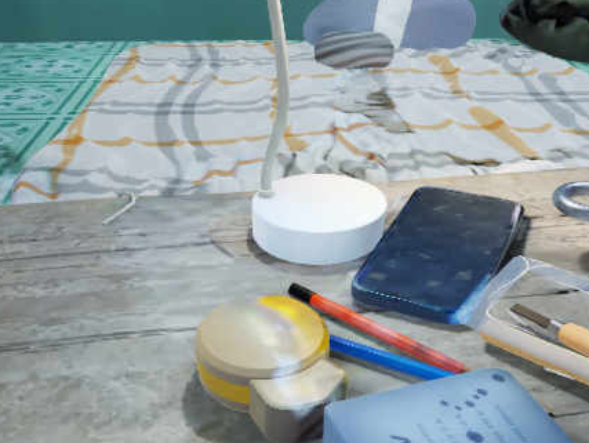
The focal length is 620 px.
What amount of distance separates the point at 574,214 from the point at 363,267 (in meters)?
0.142

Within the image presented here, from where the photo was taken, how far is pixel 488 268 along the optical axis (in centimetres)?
40.8

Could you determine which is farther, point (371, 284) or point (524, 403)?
point (371, 284)

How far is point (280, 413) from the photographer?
27.9 cm

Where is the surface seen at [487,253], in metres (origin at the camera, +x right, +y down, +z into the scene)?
(0.132, 0.022, 0.425)

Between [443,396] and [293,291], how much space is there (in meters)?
0.140

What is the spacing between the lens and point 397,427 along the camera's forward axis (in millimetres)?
261

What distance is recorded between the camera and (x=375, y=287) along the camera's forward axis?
38.8 cm

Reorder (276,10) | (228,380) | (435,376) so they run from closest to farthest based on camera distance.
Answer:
1. (228,380)
2. (435,376)
3. (276,10)

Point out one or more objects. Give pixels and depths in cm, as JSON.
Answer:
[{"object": "blue pencil", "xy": [403, 363], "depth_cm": 32.9}, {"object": "dark smartphone", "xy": [436, 279], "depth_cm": 39.6}, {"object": "beige yellow disc", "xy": [279, 376], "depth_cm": 29.5}]

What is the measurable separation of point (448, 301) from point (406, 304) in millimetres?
26

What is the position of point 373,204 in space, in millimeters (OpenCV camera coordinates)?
(58, -12, 456)

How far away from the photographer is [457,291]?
383 mm

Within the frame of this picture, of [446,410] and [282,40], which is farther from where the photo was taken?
[282,40]

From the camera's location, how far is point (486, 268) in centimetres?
40.8

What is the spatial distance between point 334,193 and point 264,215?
6.3cm

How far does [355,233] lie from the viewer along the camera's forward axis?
42.7 centimetres

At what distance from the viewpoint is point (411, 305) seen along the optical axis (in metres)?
0.374
